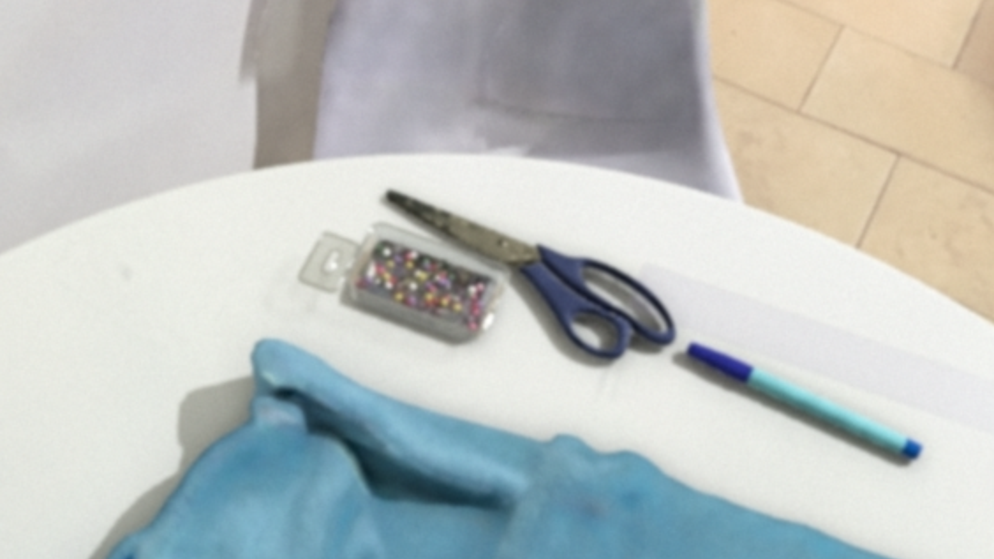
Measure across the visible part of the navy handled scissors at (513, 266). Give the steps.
True size: about 18.2 cm
Edge pixels: (408, 214), (671, 345)
Apparent size = sqrt((671 - 408)^2 + (345 - 214)^2) = 294 px
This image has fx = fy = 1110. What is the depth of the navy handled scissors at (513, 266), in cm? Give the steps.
Depth = focal length * true size / apparent size = 1110 * 18.2 / 294 = 68.7 cm
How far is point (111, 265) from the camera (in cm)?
67.7
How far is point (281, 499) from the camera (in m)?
0.572
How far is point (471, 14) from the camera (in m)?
1.042
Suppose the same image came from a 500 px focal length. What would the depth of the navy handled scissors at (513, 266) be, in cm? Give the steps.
Depth = focal length * true size / apparent size = 500 * 18.2 / 294 = 31.0 cm
